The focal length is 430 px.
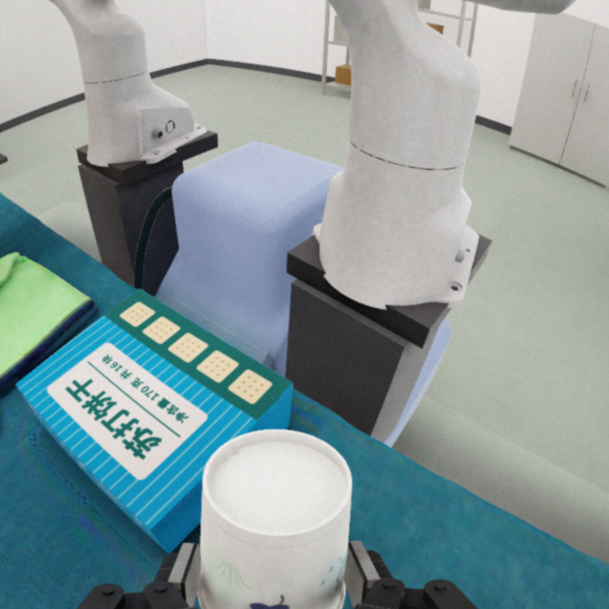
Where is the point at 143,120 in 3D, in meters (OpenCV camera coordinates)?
(-0.248, -0.291, 0.593)

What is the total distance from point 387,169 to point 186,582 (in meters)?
0.31

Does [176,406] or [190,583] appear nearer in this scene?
[190,583]

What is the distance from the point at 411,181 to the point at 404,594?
0.953 feet

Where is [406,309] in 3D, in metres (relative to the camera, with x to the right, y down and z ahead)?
(0.097, 0.005, 0.398)

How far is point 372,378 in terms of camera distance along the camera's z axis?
0.46 meters

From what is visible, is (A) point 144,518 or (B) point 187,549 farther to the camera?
(A) point 144,518

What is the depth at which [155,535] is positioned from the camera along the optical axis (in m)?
0.21

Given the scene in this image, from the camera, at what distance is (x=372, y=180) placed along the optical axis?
344 millimetres

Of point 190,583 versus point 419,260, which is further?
point 419,260

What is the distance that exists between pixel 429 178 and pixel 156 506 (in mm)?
308

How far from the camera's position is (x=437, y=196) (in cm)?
34.3

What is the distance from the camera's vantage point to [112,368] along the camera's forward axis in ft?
0.92

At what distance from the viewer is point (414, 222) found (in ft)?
1.17

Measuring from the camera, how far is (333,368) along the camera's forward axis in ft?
1.61

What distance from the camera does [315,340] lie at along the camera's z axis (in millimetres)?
485

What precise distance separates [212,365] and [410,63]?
0.853ft
